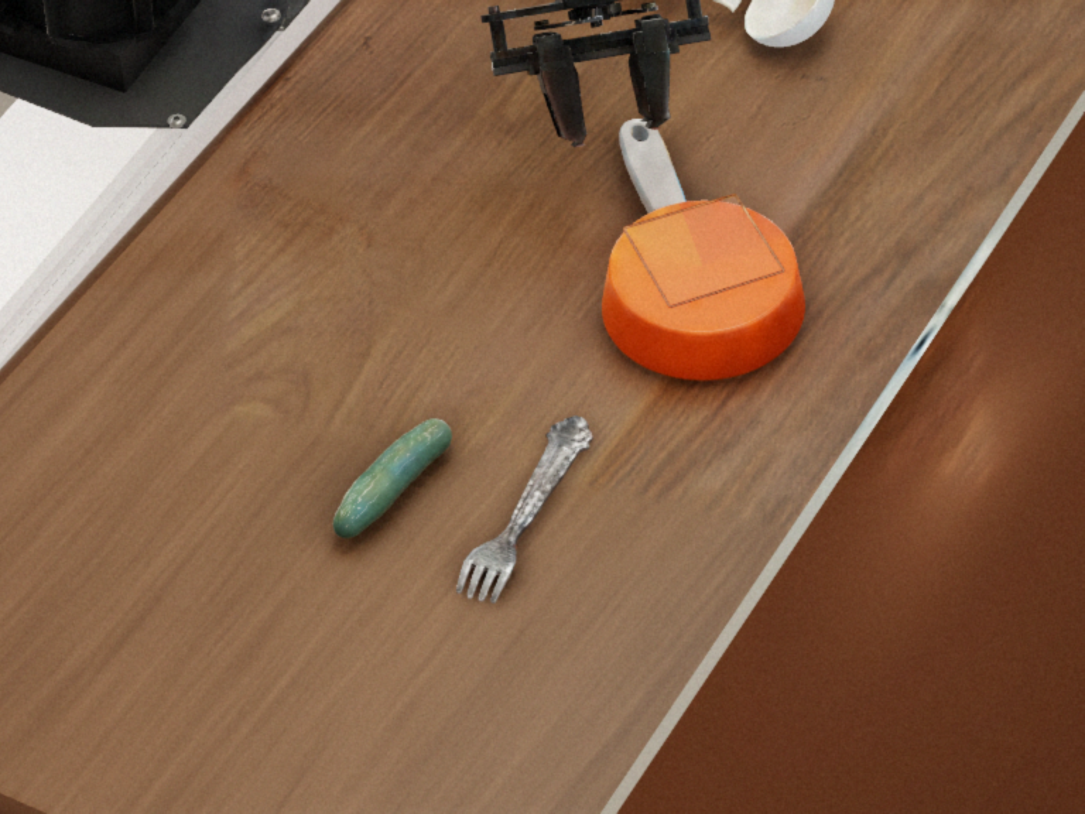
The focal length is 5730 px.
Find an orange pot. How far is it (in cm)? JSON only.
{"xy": [687, 305], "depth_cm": 254.3}
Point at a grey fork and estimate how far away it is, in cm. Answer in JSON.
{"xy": [571, 430], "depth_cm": 252.8}
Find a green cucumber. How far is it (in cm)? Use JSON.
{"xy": [351, 513], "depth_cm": 248.6}
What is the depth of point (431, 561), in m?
2.484
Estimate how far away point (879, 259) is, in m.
2.597
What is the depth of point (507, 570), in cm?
246.8
